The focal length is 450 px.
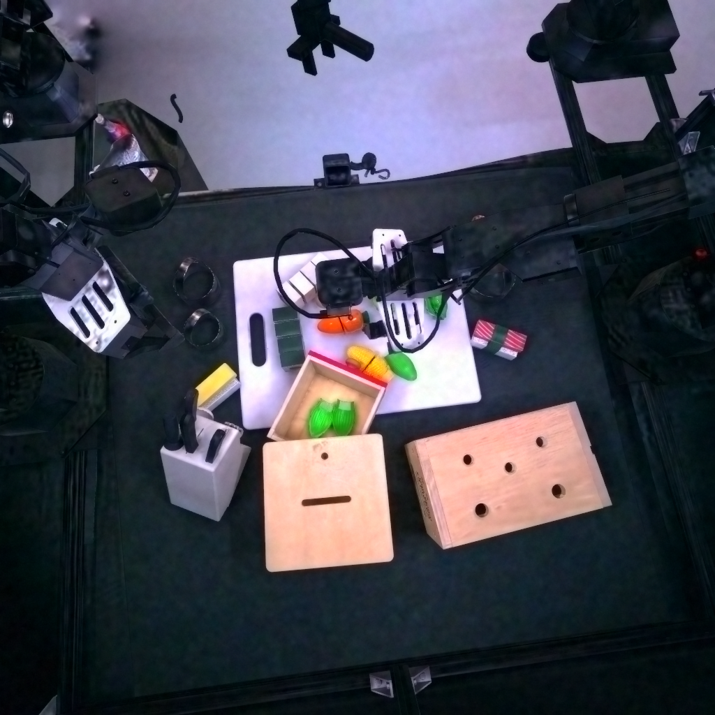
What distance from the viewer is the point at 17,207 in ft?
1.077

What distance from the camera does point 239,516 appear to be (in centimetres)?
64.5

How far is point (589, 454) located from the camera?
1.768 ft

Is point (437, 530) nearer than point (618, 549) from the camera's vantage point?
Yes

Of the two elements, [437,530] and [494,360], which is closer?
[437,530]

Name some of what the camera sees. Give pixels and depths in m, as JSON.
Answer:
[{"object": "knife block", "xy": [188, 473], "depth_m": 0.546}, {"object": "small metal container", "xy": [212, 346], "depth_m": 0.685}, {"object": "wooden drawer box", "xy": [320, 516], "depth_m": 0.539}]

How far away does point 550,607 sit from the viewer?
2.029 feet

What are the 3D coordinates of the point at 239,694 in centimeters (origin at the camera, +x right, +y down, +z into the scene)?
(-15.2, 43.5, 57.7)

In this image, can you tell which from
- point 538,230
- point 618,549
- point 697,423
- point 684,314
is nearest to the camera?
point 538,230

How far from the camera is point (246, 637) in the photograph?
60.9cm

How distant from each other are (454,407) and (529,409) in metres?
0.115

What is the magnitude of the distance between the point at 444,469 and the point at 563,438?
0.150 m

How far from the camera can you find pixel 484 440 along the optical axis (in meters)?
0.542

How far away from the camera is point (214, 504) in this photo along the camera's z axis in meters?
0.585

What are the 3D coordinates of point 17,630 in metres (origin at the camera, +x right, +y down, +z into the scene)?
(-0.466, 0.374, 0.611)

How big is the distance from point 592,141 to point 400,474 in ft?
2.193

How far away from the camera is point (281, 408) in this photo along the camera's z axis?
0.584m

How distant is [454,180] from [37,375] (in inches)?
27.24
